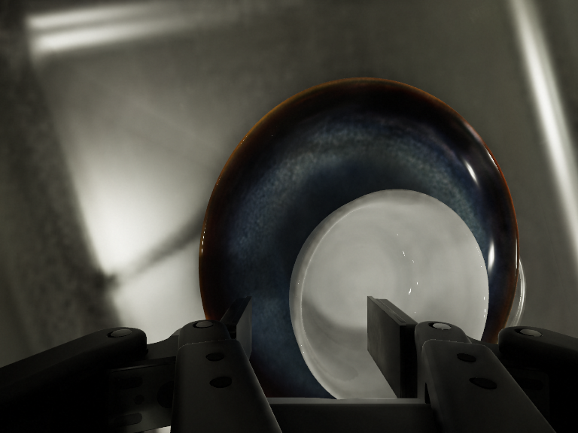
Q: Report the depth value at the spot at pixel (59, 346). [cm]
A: 6.7 cm
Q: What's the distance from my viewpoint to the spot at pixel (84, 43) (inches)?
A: 7.1 in
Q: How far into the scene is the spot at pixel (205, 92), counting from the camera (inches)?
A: 7.8 in
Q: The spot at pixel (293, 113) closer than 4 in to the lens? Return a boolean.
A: false
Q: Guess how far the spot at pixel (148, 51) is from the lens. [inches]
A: 7.4 in
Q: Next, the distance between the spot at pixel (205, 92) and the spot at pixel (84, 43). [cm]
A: 7.0 cm
